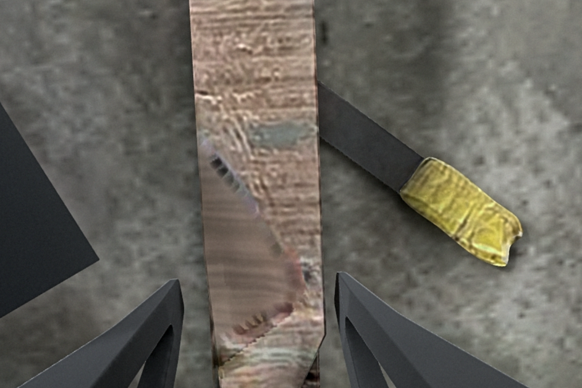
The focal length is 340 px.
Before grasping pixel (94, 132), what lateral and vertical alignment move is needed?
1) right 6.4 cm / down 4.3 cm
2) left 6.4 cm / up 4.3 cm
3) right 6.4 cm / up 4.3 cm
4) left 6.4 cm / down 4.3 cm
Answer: 2) left 6.4 cm / up 4.3 cm
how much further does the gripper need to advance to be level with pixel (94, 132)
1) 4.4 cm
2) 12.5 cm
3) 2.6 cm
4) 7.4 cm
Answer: 1) 4.4 cm
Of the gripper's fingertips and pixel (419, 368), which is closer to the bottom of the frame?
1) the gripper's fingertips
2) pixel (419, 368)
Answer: 2) pixel (419, 368)
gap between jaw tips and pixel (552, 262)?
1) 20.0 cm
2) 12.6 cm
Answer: 2) 12.6 cm
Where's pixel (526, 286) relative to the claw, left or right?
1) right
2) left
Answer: 1) right
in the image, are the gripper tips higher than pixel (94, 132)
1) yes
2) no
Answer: 2) no
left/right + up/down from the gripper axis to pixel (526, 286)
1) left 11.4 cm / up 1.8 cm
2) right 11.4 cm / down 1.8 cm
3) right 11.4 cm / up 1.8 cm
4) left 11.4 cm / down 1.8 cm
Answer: 2) right 11.4 cm / down 1.8 cm
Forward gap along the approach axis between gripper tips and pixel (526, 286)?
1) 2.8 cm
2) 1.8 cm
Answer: 2) 1.8 cm
